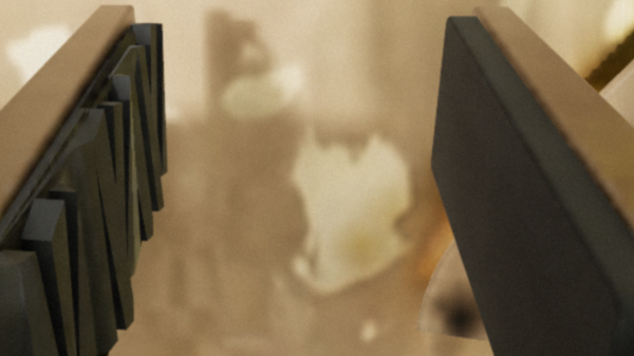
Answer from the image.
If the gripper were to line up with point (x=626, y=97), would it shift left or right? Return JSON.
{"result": "right"}
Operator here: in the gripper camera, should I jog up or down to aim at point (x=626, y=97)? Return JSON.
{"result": "down"}
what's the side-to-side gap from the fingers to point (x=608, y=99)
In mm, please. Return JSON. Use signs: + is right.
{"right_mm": 46}
